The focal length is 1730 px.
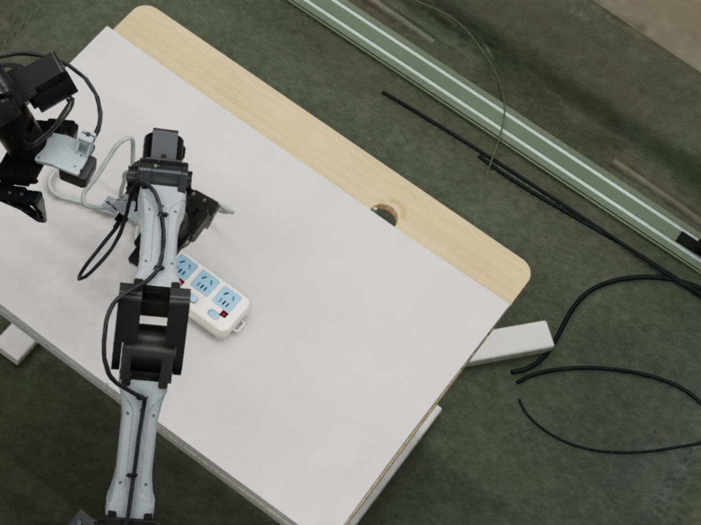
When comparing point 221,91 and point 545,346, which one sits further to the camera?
point 545,346

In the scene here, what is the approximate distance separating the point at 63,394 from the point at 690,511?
3.978 ft

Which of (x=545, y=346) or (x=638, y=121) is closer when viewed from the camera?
(x=545, y=346)

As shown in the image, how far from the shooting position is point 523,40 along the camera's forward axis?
12.428 ft

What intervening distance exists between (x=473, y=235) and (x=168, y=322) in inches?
29.19

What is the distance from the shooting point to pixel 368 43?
3.689 m

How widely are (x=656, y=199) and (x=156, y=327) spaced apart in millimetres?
1683

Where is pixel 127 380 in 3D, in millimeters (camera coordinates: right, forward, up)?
(-286, 2232, -153)

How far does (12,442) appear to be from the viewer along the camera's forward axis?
124.23 inches

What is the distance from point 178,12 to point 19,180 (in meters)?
1.334

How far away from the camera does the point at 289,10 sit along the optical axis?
146.41 inches

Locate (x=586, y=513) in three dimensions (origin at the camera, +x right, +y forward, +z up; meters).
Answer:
(0.447, 3.284, -0.477)

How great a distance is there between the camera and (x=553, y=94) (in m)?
3.734

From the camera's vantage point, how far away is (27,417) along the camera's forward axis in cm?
318.3

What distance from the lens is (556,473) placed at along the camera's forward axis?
331.3 centimetres

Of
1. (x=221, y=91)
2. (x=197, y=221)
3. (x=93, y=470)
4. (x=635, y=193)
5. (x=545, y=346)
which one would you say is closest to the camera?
(x=197, y=221)

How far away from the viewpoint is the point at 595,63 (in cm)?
379.3
